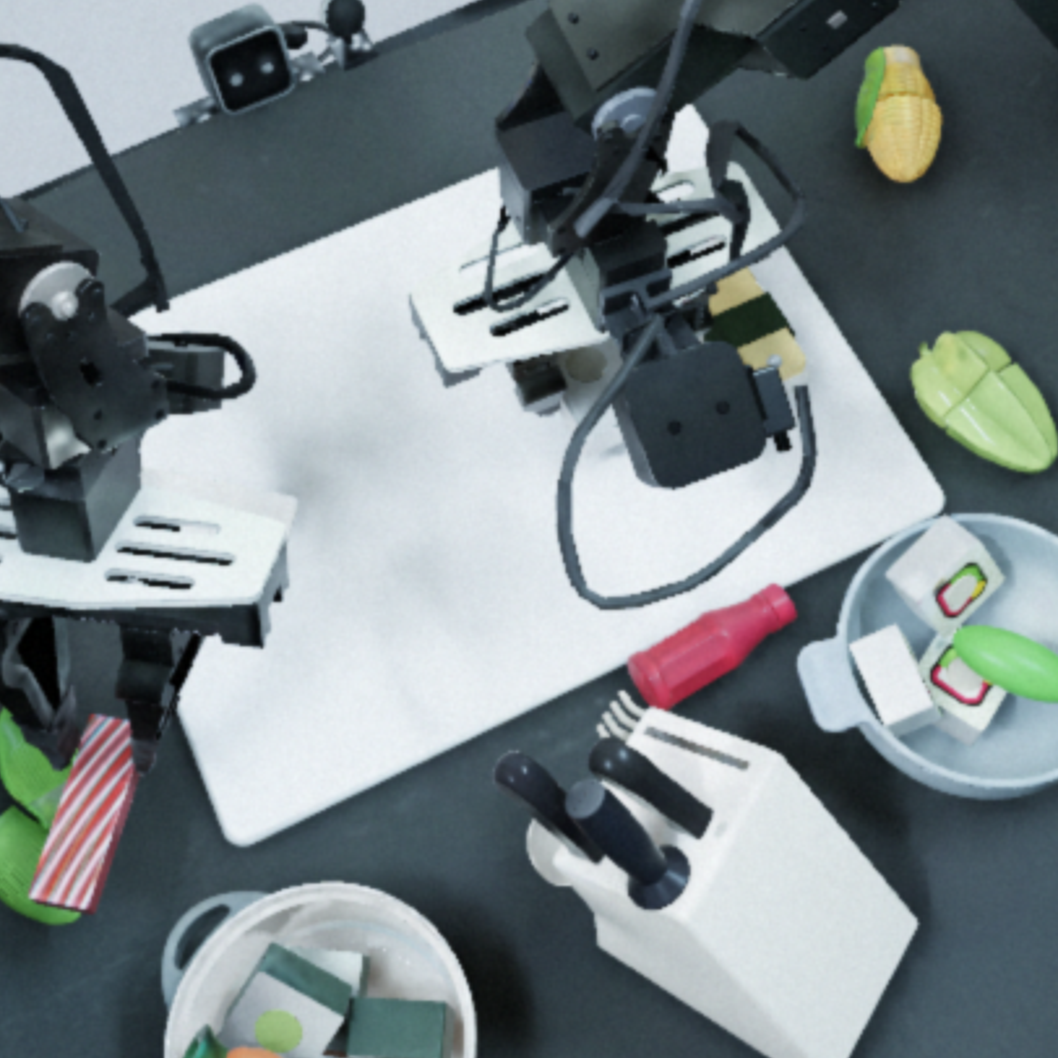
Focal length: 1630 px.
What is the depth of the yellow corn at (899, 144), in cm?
81.5
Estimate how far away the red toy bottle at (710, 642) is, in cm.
72.2
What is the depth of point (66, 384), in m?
0.52
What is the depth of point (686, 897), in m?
0.55
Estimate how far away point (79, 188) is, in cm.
86.4
